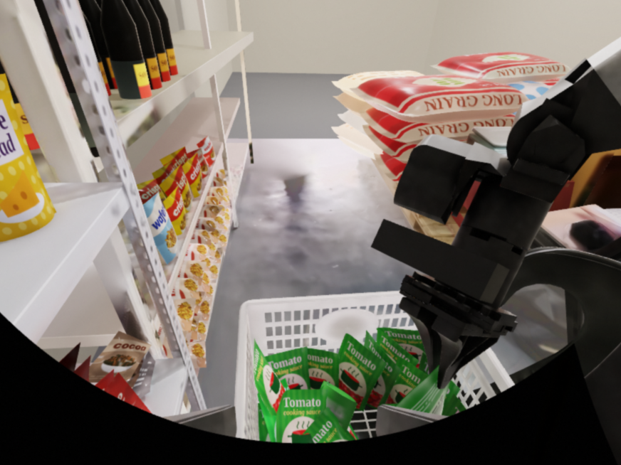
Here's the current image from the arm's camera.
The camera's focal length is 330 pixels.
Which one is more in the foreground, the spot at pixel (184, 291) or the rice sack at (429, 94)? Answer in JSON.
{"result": "spot at pixel (184, 291)"}

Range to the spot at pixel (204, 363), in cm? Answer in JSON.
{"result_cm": 119.1}

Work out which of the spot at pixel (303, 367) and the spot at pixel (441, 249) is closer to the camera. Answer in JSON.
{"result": "spot at pixel (441, 249)"}

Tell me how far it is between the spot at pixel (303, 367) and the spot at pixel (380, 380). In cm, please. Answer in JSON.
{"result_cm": 17.6}

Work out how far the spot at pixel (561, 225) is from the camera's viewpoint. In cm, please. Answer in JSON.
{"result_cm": 140.4}

